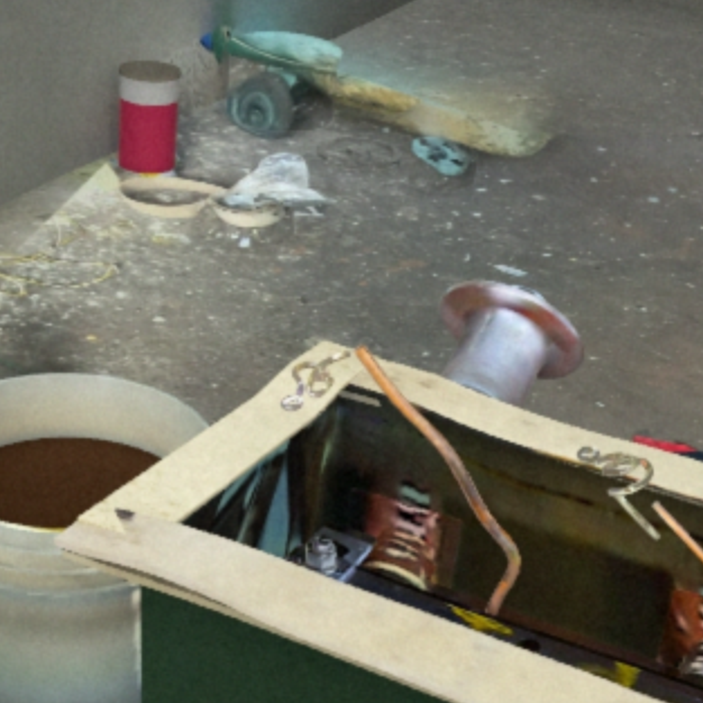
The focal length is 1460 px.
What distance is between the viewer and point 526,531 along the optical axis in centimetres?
102.4

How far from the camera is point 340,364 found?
3.433 ft

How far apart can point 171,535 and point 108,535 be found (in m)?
0.035

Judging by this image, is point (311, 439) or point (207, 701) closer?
point (207, 701)

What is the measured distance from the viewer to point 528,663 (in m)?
0.732

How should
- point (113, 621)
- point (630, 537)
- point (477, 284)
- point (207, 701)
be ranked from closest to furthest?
point (207, 701)
point (630, 537)
point (477, 284)
point (113, 621)

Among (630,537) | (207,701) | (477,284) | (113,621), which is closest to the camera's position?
(207,701)

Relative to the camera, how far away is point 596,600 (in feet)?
3.351

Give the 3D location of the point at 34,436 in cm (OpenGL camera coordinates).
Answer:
(-35.2, -9.5, -160.7)

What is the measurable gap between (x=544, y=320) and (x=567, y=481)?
17.9cm

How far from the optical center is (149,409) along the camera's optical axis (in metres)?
1.588

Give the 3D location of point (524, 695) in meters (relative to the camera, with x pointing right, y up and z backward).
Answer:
(0.085, -0.168, -0.712)

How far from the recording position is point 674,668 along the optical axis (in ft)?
3.323

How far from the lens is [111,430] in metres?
1.615

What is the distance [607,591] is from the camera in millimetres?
1015

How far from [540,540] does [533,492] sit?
0.122 ft

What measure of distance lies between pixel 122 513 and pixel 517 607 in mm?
356

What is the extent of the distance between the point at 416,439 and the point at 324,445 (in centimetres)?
6.7

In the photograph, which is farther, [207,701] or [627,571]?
[627,571]

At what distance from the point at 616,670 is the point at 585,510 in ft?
0.379

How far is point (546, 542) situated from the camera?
40.19 inches

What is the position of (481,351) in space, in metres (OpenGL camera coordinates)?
(0.100, 0.000, -1.132)
